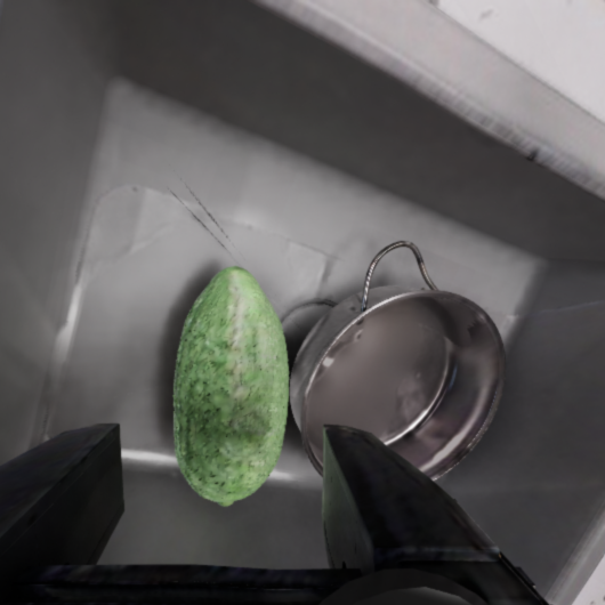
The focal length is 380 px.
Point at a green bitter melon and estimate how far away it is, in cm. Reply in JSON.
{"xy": [247, 400], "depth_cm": 12.4}
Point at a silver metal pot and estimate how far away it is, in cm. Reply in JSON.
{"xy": [394, 352], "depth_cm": 18.2}
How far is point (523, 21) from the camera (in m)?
0.085
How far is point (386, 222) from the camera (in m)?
0.163
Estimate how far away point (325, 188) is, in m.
0.153
